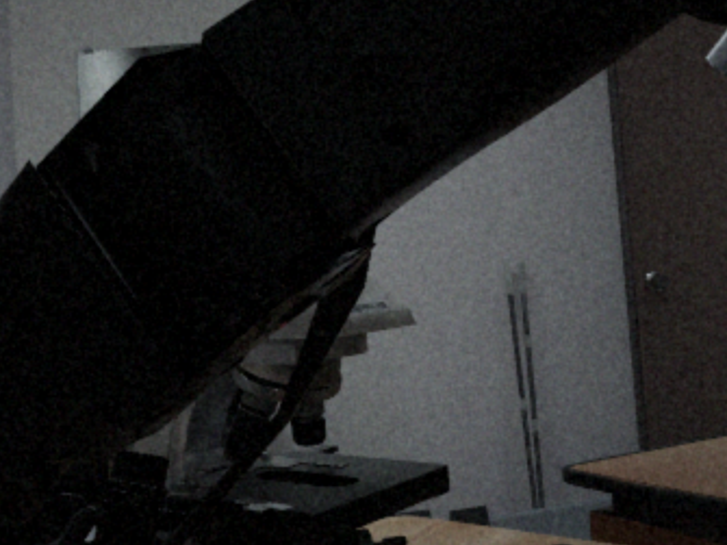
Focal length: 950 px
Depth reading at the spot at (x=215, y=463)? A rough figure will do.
Looks like 69cm.

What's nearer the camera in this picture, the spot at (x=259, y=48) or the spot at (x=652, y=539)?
The spot at (x=259, y=48) is closer.

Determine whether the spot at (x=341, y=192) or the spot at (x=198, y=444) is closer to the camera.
The spot at (x=341, y=192) is closer.

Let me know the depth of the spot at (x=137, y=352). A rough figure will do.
Roughly 26cm.

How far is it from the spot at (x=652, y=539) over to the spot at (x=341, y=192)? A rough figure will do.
Roughly 122cm in a straight line.

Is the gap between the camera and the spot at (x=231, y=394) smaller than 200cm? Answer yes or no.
yes

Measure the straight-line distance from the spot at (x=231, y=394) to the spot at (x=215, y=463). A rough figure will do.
Close to 5cm.

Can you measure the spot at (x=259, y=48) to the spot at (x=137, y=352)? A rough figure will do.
Just about 9cm.

